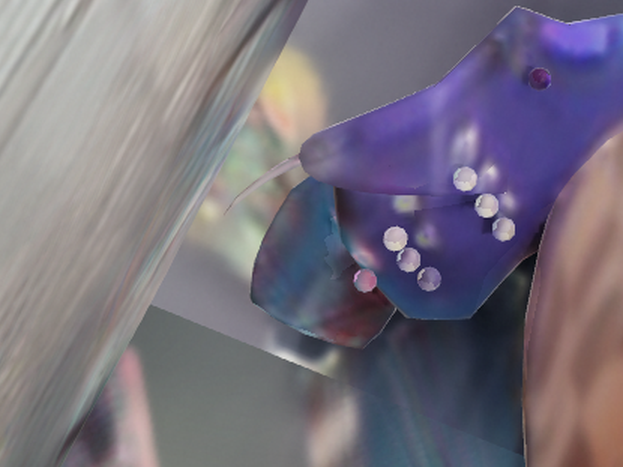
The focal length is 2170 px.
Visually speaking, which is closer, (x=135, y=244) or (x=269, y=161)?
(x=135, y=244)

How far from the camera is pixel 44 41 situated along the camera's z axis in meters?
0.635

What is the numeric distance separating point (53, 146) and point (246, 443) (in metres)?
0.199

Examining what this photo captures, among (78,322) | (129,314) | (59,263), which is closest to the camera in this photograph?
(59,263)

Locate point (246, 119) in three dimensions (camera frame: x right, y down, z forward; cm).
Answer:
(-2.6, -4.6, 88.4)

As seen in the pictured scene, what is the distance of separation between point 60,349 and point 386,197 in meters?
0.132

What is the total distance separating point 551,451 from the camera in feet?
2.611

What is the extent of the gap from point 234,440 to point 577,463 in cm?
13.7

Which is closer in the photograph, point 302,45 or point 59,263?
point 59,263

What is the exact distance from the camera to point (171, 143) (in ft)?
2.640

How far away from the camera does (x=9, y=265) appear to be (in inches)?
27.53

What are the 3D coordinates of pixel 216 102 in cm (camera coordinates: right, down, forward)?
(-3.6, -5.0, 83.7)

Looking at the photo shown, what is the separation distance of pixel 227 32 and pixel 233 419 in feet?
0.498

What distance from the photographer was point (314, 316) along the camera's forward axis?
0.823m

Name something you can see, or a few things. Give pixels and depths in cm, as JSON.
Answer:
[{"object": "purple beaded craft", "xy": [397, 179], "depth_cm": 78.0}]

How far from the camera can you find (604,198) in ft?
2.653

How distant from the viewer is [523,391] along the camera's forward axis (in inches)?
31.73

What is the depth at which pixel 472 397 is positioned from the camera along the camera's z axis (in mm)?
839
